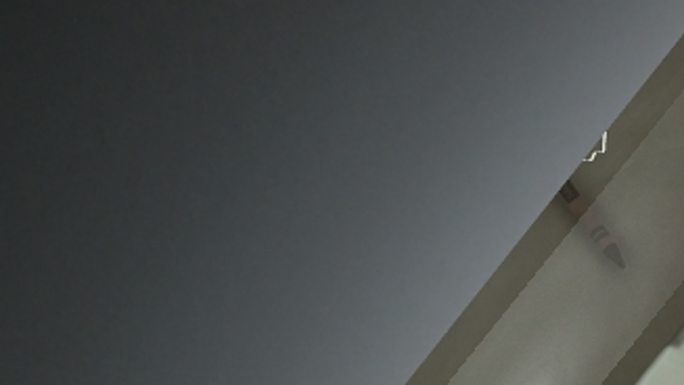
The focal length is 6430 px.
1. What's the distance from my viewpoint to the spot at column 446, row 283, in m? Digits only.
1.98
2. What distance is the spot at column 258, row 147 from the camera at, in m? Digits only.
1.74
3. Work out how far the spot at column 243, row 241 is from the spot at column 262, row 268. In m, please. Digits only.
0.03
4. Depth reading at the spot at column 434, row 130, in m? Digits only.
1.88
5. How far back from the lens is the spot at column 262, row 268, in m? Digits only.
1.80
